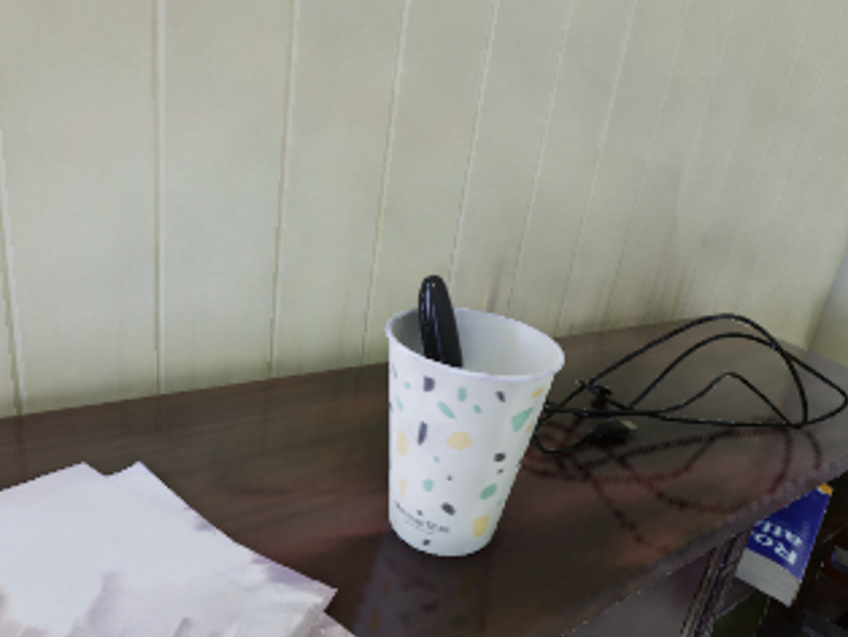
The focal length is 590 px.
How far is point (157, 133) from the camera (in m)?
0.375
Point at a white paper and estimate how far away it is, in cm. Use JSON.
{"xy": [44, 587], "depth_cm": 25.0}
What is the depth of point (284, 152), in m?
0.425
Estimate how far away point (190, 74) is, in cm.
37.2
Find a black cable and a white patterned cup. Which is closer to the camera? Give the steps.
Black cable: at (603, 427), depth ≈ 45.0 cm
White patterned cup: at (444, 484), depth ≈ 28.9 cm
Depths: 28.9 < 45.0
Closer: white patterned cup
